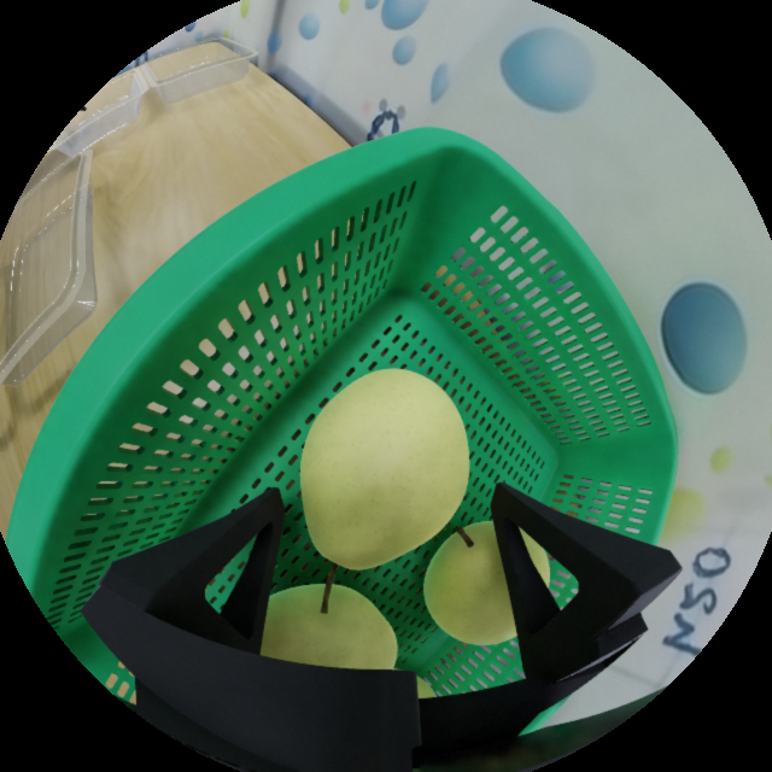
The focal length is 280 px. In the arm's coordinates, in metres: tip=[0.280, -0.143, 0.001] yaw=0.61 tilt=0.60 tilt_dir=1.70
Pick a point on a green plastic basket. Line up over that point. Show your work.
Green plastic basket: at (421, 238)
Spot straight below the gripper: (360, 482)
Error right in the picture ≈ 0.022 m
Error up in the picture ≈ 0.130 m
Picture right, in the arm's axes = (cos(yaw), sin(yaw)) = (cos(0.61), sin(0.61)) = (0.820, 0.573)
Picture up, in the arm's axes = (-sin(yaw), cos(yaw)) = (-0.573, 0.820)
Move = error right × picture right + error up × picture up = 0.022 × (0.820, 0.573) + 0.130 × (-0.573, 0.820) = (-0.056, 0.119) m
New position = tip + move = (0.280, -0.143) + (-0.056, 0.119) = (0.224, -0.024) m
Distance to move = √((-0.056)² + 0.119²) = 0.132 m
Lined up before the move (within 0.02 m)? 0.132 ≥ 0.02, so no
